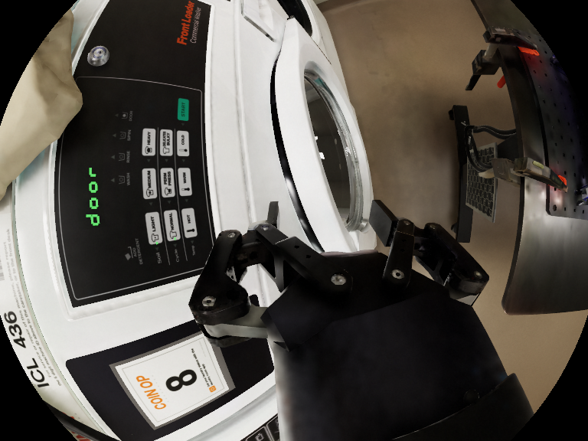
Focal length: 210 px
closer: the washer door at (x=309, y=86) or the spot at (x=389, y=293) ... spot at (x=389, y=293)
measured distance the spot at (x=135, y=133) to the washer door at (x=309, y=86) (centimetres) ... 48
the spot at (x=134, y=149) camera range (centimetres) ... 12
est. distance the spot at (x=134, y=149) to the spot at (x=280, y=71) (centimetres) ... 25
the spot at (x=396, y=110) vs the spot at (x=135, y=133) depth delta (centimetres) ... 75
